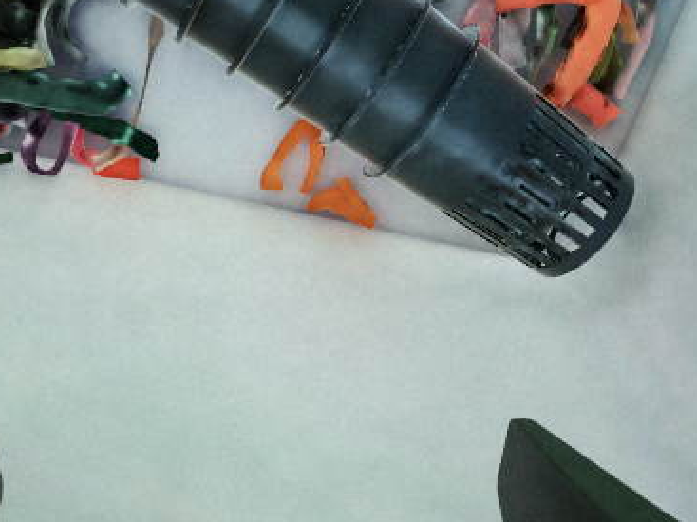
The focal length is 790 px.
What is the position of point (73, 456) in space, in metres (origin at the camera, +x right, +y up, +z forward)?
(-0.075, -0.053, 0.208)

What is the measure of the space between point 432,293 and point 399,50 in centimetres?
11.1

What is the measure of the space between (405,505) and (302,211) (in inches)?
8.71

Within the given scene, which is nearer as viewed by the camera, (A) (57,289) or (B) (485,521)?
(B) (485,521)

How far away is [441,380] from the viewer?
297 mm

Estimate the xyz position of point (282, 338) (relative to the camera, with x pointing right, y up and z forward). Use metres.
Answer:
(-0.025, -0.029, 0.295)

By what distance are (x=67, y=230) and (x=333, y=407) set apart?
0.491ft

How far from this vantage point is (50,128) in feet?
1.306

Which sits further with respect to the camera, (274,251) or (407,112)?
(274,251)

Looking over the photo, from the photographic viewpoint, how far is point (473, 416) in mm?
280

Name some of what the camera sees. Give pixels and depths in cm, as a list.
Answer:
- orange strip [268, 173]: 41.0 cm

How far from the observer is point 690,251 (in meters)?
0.339

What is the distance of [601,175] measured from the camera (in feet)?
1.169

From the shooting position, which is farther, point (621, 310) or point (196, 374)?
point (621, 310)

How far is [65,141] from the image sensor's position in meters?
0.378

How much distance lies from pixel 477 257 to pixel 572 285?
5.0cm

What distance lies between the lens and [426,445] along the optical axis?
0.840 feet

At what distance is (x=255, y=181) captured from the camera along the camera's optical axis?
41.4 cm
